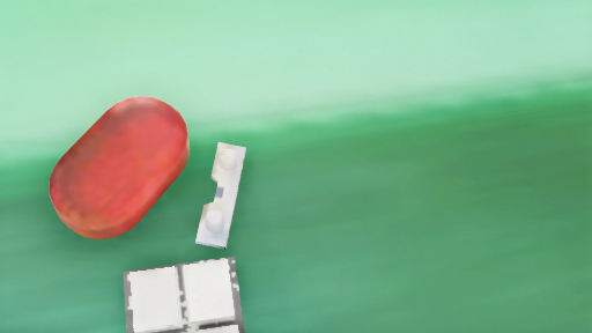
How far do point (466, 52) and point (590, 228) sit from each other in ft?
0.289

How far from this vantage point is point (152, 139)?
0.251 m

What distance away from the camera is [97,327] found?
0.770 ft

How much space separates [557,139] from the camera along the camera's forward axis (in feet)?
0.930

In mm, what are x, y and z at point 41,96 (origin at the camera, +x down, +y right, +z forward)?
(-27, -99, 275)

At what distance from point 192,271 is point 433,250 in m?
0.086

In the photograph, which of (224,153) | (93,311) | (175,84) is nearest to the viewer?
(93,311)

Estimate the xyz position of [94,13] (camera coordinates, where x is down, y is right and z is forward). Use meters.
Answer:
(-0.064, -0.084, 0.297)

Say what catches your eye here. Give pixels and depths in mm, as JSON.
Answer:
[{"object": "red oval block", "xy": [152, 152], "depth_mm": 248}, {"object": "small white notched plate", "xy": [222, 168], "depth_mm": 262}]

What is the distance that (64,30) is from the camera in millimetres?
291

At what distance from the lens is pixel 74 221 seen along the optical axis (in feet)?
0.779

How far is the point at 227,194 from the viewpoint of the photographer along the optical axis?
258 mm

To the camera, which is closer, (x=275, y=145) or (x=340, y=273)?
(x=340, y=273)

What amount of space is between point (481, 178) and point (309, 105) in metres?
0.072

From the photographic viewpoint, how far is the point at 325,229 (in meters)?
0.257

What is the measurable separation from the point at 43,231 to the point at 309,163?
0.099m

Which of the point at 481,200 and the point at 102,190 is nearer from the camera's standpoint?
the point at 102,190

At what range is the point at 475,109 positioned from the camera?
0.288m
